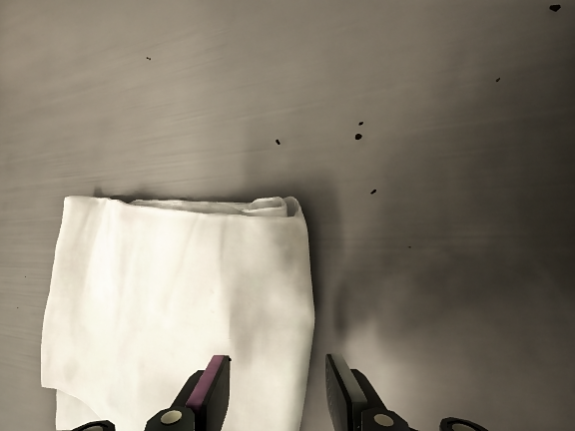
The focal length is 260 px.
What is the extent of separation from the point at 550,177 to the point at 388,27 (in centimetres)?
10.6

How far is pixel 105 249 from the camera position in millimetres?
171

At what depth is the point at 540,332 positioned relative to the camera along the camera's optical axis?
0.373 ft

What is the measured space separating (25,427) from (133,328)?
0.167 metres

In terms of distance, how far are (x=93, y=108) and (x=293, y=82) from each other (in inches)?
6.76

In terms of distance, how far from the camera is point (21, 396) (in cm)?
21.1

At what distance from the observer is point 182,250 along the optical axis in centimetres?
14.5

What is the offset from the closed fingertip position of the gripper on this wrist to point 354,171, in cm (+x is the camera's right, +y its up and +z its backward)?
(4.0, 9.4, -2.6)

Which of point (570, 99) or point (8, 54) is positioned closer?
point (570, 99)

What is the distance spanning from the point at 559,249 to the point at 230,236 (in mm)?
144

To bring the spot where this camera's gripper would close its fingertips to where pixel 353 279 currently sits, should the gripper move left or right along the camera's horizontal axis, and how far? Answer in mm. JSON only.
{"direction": "right", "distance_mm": 39}

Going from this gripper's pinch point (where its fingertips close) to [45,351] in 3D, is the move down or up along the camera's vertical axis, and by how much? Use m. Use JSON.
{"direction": "down", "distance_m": 0.026}

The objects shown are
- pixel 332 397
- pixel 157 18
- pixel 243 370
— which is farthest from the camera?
pixel 157 18

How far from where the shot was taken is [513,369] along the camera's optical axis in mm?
116

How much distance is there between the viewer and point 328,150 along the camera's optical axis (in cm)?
14.6

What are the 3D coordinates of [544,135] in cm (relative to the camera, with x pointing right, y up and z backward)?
(11.2, 3.5, -11.8)

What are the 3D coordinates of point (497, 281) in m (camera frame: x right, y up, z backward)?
(0.093, -0.030, -0.119)

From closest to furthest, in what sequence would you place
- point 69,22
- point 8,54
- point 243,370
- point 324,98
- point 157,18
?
point 243,370 → point 324,98 → point 157,18 → point 69,22 → point 8,54

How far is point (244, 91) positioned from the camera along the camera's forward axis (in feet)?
0.543

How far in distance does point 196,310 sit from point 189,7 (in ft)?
0.678

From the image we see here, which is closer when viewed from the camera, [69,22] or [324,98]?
[324,98]

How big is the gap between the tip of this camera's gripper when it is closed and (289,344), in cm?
1.3

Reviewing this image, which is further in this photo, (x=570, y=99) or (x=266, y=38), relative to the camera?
(x=266, y=38)

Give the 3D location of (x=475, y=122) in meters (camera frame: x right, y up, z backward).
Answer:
(0.088, 0.044, -0.126)

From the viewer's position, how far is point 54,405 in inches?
7.80

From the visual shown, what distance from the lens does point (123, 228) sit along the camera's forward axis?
0.163 metres

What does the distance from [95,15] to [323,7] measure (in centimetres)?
20.0
